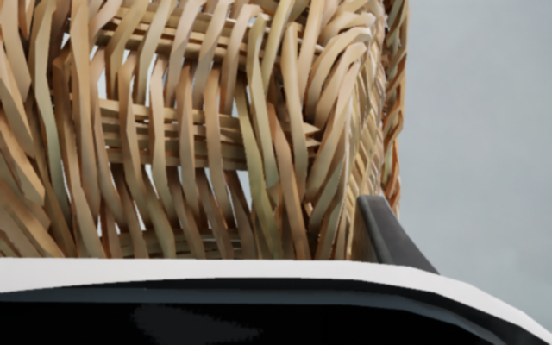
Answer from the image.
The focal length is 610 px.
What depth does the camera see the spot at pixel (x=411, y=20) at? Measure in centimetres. about 43.0 centimetres
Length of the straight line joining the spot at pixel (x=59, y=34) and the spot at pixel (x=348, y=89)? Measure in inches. about 2.1 inches
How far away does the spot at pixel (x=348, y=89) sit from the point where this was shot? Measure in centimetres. about 11.5 centimetres
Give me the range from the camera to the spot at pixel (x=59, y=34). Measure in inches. about 4.3 inches
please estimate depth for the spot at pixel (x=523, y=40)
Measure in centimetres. about 40.4 centimetres
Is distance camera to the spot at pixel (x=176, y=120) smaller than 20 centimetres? yes
